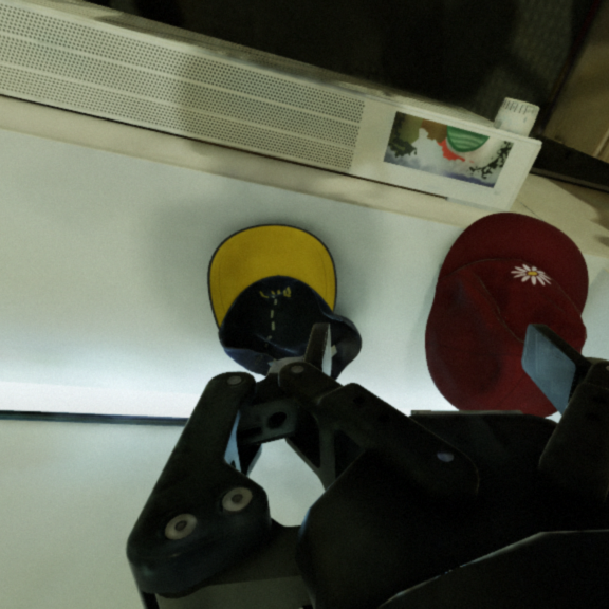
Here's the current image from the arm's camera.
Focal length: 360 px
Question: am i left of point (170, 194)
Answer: No.

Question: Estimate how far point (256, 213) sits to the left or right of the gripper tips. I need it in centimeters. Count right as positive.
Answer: -16.4

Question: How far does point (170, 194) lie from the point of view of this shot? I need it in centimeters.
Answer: 44.0

